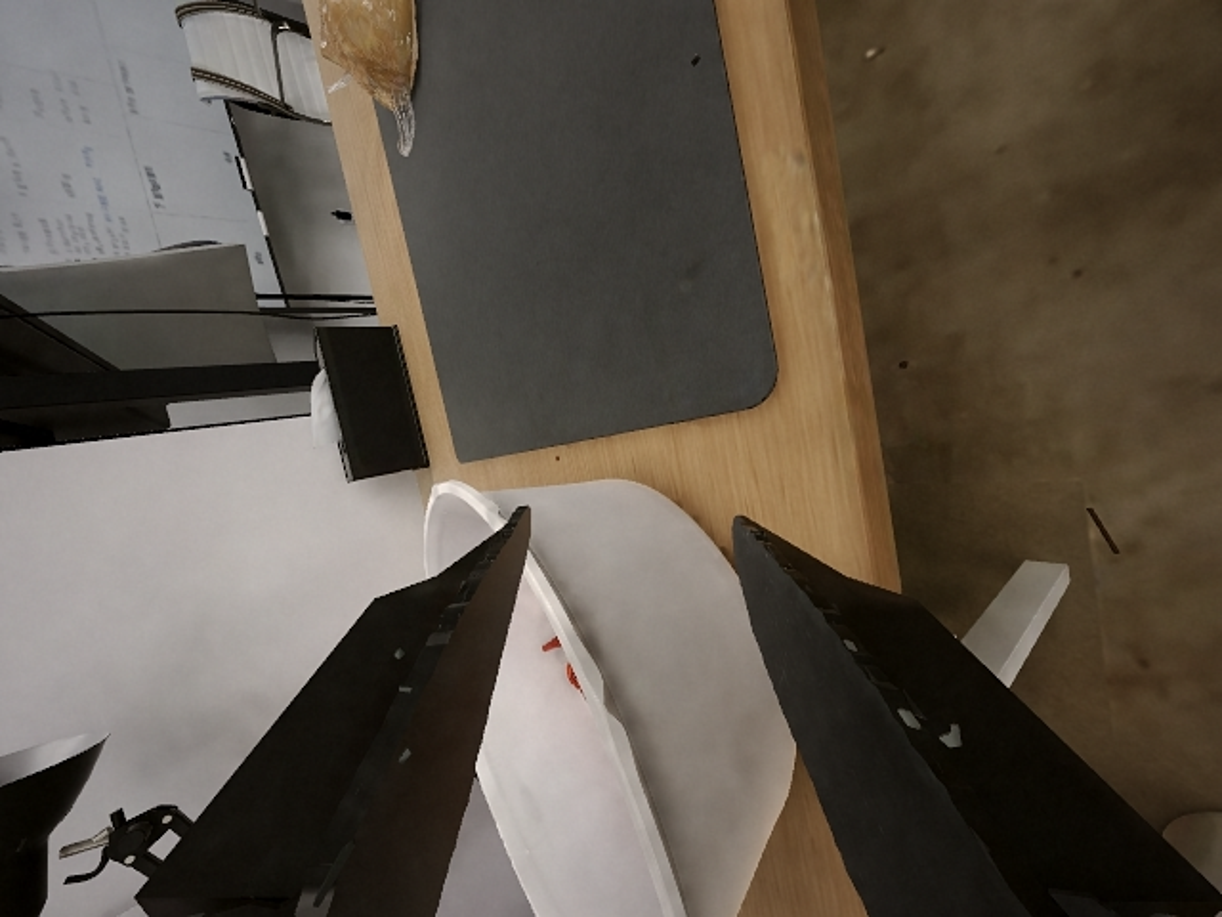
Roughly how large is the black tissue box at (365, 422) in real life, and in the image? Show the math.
True size ≈ 20.0 cm
Edges: (347, 327), (376, 477)
Size in the image = √((376 − 347)² + (477 − 327)²) = 153 px
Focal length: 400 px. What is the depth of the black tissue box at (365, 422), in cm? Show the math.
Distance from the camera = focal length × true size / size in the image = 400 × 20.0 / 153 = 52.3 cm
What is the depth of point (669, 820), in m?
0.110
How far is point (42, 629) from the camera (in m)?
0.448
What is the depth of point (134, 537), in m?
0.492
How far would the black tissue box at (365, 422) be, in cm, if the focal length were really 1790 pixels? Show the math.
Distance from the camera = focal length × true size / size in the image = 1790 × 20.0 / 153 = 234.0 cm
